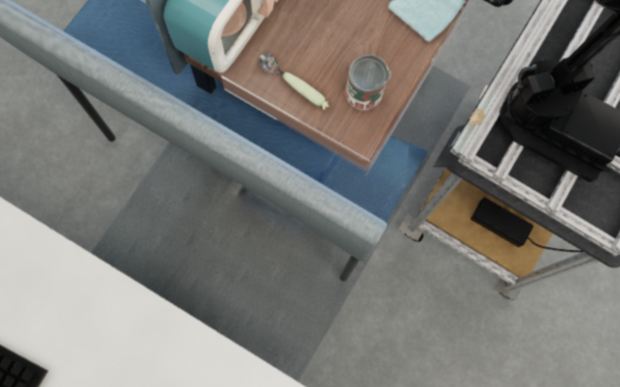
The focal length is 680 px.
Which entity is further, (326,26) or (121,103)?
(326,26)

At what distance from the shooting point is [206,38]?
1.06 meters

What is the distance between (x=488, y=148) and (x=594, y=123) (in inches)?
7.31

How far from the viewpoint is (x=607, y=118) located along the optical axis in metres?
1.11

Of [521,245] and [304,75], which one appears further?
[521,245]

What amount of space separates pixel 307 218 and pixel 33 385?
1.601 feet

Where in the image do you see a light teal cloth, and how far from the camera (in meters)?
(421,9), 1.227 meters

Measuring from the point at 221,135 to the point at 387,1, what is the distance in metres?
0.45

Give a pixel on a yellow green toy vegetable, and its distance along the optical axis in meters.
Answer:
(298, 85), 1.177 meters

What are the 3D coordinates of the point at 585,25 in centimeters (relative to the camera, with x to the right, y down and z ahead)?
(51.1, -31.1, 124.3)

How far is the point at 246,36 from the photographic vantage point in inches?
46.87

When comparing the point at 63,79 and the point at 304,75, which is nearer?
the point at 304,75

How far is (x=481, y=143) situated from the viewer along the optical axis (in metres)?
1.17

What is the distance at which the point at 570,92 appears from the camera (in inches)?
42.40

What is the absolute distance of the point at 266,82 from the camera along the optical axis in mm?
1193

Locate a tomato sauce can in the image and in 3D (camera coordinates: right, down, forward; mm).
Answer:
(366, 70), at (93, -205, 1122)

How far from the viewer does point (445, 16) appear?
48.28 inches

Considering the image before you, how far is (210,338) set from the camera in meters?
1.05

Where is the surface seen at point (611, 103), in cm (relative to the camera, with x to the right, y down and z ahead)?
(54.3, -16.2, 120.5)

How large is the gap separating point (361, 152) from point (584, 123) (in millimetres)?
373
